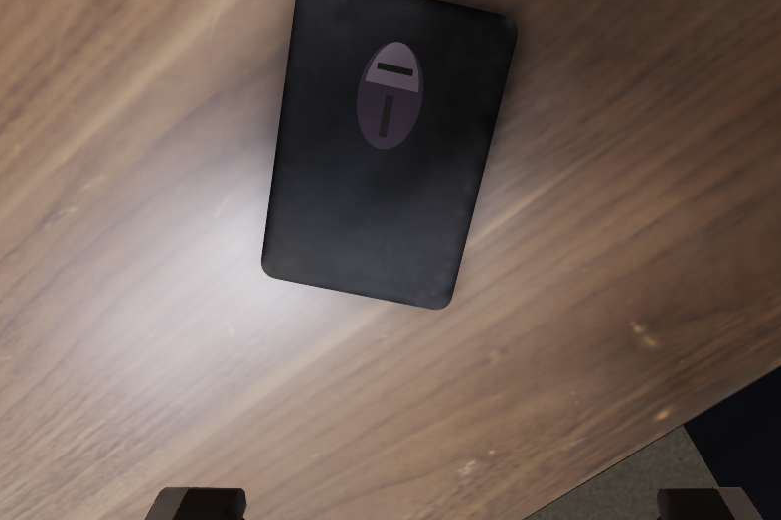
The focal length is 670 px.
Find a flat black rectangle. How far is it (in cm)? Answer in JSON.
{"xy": [354, 95], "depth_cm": 20.6}
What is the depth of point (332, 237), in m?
0.22
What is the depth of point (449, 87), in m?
0.20
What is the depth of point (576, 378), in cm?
24.9
